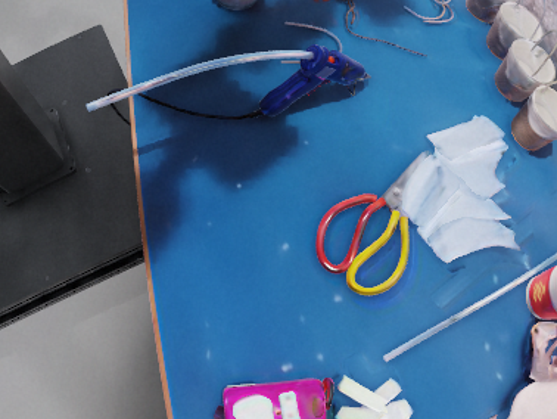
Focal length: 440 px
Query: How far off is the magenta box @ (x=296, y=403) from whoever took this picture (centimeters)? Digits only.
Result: 38.6
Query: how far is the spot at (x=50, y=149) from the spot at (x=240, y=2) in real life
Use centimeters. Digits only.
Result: 45.9
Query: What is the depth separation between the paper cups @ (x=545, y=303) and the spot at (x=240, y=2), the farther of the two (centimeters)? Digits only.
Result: 11.2
